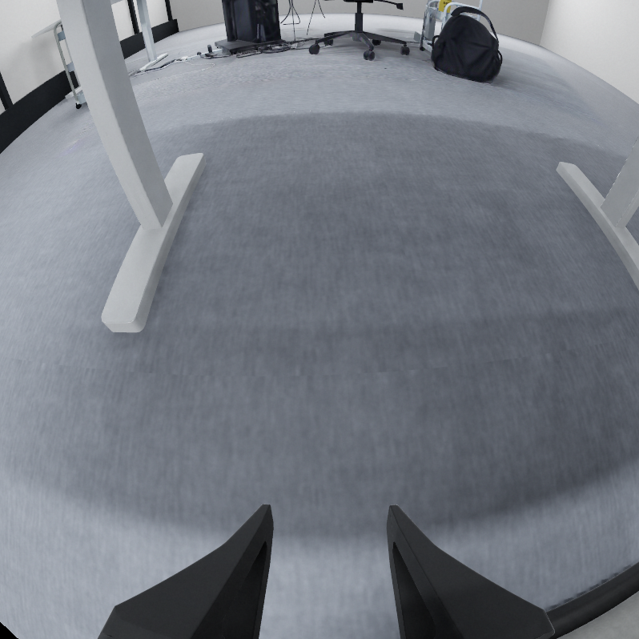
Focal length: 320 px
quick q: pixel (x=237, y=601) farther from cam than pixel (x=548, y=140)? No.
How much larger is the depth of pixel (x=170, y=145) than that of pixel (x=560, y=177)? 14.0 cm.
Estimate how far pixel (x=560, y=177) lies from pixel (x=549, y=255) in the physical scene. 46.4 cm.
